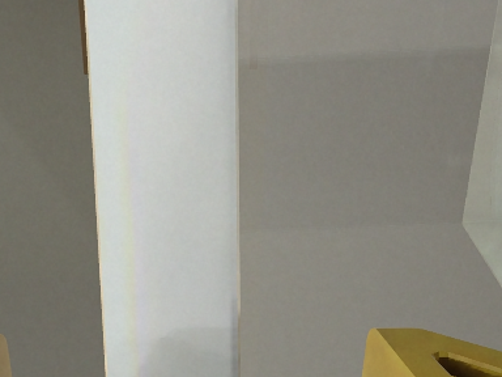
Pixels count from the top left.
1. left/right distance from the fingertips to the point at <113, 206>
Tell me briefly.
For the point at <113, 206>: 0.8cm to the left.
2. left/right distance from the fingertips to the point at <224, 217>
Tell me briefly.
For the point at <224, 217>: 0.5cm to the right.
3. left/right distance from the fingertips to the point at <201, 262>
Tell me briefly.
For the point at <201, 262>: 0.3cm to the right.
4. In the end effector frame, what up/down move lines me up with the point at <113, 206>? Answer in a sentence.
It's 1.2cm up.
